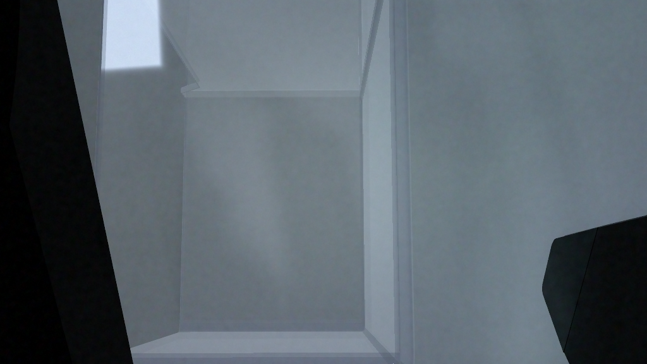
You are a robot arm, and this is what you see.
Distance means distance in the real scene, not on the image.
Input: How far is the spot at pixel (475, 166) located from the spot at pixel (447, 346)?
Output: About 0.053 meters
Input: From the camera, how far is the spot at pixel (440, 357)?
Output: About 0.203 meters
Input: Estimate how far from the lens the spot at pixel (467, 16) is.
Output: About 0.217 meters
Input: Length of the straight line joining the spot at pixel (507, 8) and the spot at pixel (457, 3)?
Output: About 0.015 meters
